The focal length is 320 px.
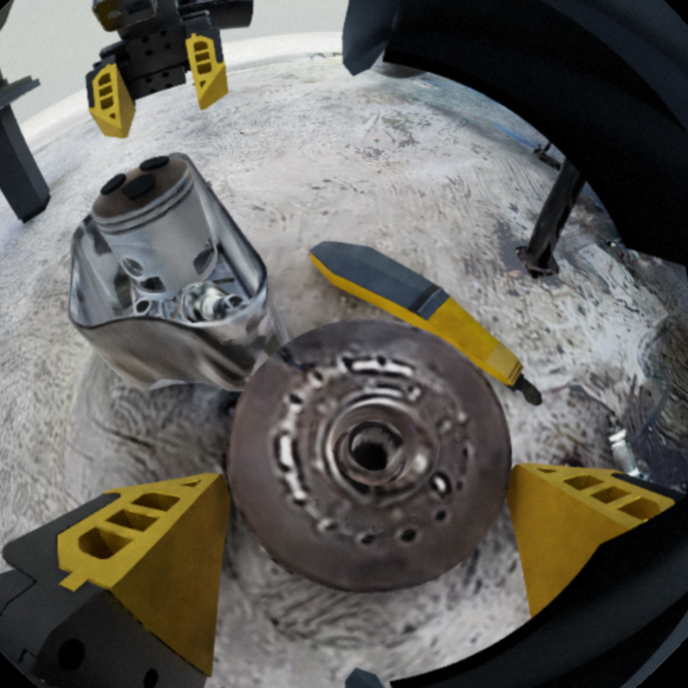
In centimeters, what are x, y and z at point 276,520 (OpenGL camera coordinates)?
(-1.9, -5.2, -8.2)

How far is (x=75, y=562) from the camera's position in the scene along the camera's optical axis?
0.104ft

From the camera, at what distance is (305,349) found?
11.2cm

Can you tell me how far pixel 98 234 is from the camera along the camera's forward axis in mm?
149

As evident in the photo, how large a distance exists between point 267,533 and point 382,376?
6.2cm

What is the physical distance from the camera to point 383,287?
0.161m

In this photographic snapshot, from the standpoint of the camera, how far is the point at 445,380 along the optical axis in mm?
107

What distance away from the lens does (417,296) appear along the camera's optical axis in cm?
15.7

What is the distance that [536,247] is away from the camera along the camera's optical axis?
0.580 feet

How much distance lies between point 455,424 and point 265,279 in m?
0.081

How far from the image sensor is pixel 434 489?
0.284 feet

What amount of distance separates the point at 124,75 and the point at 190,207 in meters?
0.189

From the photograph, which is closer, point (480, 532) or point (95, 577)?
point (95, 577)

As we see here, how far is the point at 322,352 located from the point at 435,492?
0.196ft

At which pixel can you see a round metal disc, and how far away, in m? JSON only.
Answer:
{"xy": [361, 383], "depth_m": 0.104}

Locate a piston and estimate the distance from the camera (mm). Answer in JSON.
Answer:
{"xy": [138, 246], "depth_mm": 126}

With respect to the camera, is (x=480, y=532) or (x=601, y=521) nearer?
(x=601, y=521)

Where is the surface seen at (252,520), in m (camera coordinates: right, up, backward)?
(-0.027, -0.052, -0.082)

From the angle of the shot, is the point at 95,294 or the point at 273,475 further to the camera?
the point at 95,294
